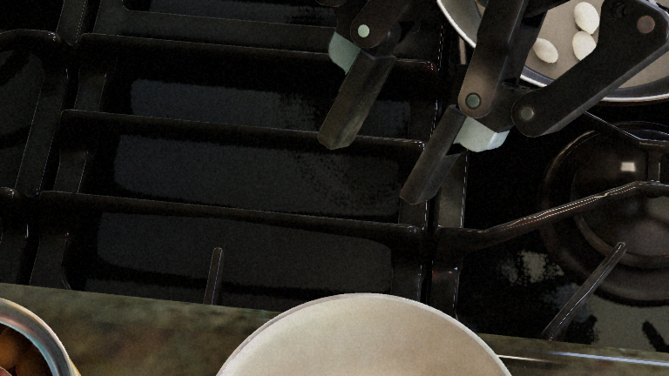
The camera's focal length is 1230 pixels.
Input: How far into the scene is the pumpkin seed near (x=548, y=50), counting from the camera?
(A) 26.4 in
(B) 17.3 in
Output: A
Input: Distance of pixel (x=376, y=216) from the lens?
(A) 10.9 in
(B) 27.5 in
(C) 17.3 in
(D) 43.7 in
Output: B
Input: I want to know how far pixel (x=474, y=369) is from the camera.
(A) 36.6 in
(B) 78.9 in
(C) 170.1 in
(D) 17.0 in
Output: D
